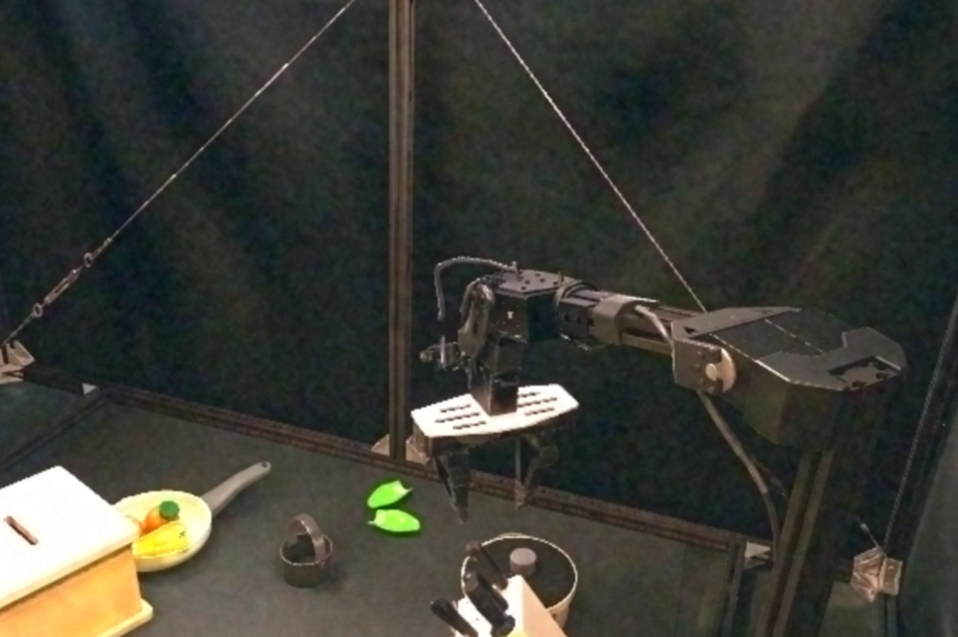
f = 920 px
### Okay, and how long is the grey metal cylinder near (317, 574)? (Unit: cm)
7.9 cm.

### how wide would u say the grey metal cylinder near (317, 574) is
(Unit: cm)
5.3 cm.

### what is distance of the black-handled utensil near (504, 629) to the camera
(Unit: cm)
76.1 cm.

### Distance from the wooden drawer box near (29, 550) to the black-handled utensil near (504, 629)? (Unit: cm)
44.0 cm.

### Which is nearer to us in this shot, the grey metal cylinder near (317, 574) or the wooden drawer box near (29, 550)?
The wooden drawer box.

